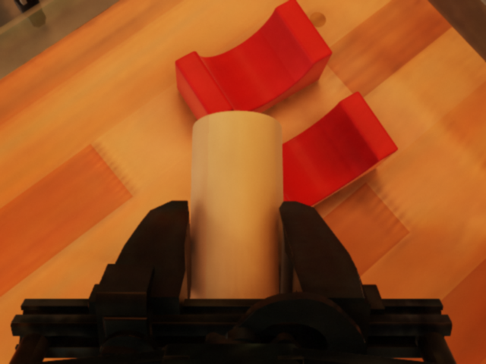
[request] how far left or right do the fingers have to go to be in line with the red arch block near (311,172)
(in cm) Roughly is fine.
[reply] Right by 3 centimeters.
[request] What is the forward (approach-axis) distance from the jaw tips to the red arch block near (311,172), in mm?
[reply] About 73 millimeters.
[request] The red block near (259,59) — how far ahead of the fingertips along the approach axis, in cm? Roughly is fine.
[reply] About 10 centimeters.
